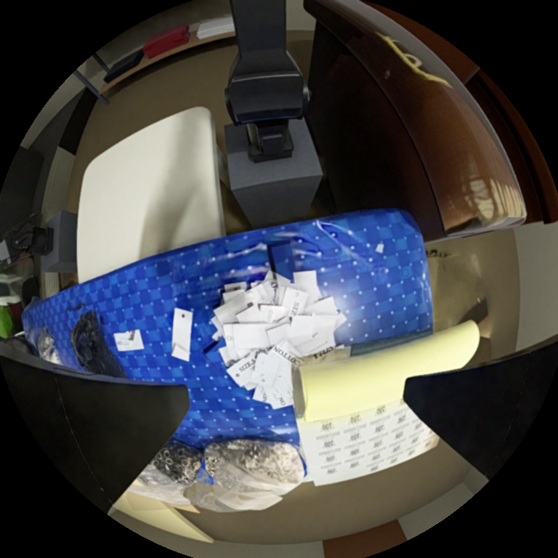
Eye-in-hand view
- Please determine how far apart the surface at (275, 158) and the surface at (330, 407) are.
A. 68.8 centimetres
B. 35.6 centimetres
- B. 35.6 centimetres
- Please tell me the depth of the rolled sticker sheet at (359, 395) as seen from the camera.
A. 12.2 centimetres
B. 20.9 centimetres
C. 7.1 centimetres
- B. 20.9 centimetres
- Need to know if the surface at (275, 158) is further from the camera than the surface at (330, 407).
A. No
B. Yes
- B. Yes
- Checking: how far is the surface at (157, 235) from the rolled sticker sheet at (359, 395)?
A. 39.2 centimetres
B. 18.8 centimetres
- A. 39.2 centimetres
